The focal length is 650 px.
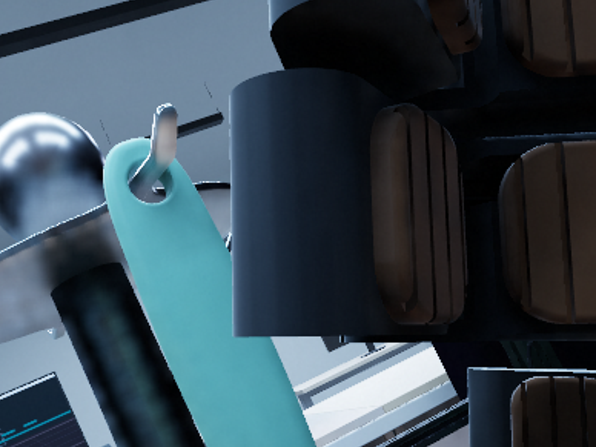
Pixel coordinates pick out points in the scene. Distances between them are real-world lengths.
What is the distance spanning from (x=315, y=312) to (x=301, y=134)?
0.042ft

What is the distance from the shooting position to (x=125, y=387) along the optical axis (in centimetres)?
13.7

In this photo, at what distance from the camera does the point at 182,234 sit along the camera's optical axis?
105 millimetres

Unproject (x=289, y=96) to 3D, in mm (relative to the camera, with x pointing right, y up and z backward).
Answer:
(-1, 9, -48)

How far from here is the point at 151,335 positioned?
14.7 cm

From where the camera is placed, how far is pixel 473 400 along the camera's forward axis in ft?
0.372

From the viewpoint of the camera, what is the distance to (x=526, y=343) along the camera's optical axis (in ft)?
4.349

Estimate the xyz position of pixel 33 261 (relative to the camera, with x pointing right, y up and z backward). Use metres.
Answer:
(-0.050, -0.007, -0.117)

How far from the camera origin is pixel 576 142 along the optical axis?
0.222ft

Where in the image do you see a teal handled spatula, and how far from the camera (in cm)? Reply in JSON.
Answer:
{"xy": [160, 258], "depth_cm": 10.2}

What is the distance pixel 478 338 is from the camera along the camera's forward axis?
69mm

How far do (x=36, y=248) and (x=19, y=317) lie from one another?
0.051 metres

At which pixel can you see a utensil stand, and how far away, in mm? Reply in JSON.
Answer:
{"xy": [60, 238], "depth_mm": 113}

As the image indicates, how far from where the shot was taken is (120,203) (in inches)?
4.06
